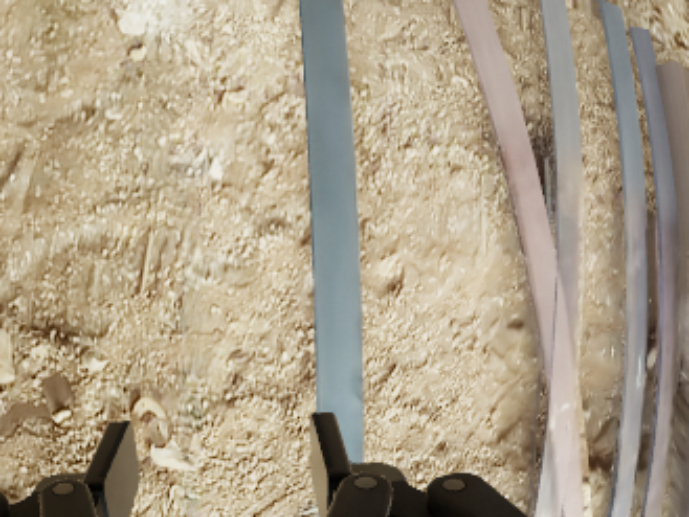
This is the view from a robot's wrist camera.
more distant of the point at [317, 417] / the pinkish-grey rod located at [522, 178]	pinkish-grey rod located at [522, 178]
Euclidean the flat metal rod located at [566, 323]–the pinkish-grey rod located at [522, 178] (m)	0.113
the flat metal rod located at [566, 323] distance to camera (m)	0.407
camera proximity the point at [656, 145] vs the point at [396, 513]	point at [396, 513]
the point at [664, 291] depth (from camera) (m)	0.436
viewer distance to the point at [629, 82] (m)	0.442
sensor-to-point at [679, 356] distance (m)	0.450
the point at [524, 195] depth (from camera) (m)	0.406
